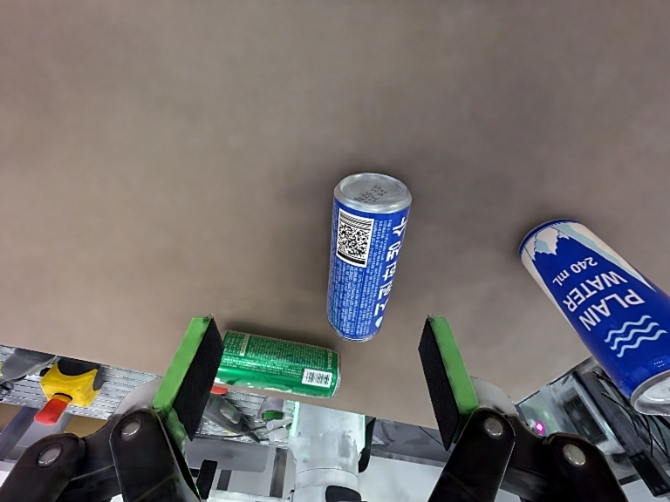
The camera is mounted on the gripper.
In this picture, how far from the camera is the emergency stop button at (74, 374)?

22 inches

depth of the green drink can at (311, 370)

12 inches

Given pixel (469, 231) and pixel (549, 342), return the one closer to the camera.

pixel (469, 231)

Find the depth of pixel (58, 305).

12 inches

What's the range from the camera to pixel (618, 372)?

7 inches

